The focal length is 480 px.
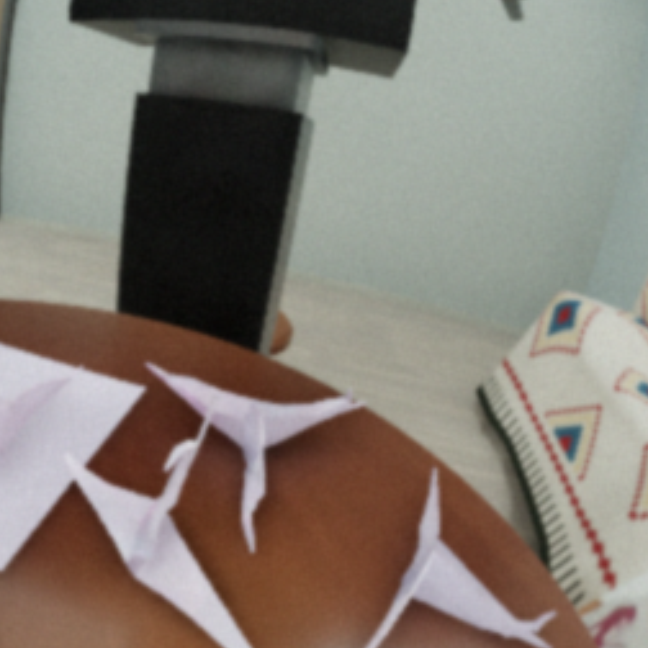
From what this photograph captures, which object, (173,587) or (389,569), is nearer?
(173,587)

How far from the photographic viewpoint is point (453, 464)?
1298mm

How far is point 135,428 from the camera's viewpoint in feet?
0.749

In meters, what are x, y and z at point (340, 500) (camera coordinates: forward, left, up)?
(0.220, -0.010, -0.084)

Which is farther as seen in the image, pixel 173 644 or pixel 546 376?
pixel 546 376

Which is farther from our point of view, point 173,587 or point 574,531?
point 574,531

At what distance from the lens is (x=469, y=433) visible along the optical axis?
147.4cm

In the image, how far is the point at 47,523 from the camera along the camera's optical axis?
156mm

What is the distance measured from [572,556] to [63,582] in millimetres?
895

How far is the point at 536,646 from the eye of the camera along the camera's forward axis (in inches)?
6.18

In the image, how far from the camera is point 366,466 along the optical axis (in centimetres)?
24.9

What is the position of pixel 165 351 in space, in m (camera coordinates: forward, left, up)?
(0.310, 0.107, -0.018)

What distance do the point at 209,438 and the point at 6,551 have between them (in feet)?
0.396

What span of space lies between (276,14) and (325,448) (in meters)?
0.339

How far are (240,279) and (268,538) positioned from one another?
283mm

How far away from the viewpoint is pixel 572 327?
132.7 cm

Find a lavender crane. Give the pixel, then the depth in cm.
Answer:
(276, 423), 22.7 cm

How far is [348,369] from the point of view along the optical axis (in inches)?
66.53
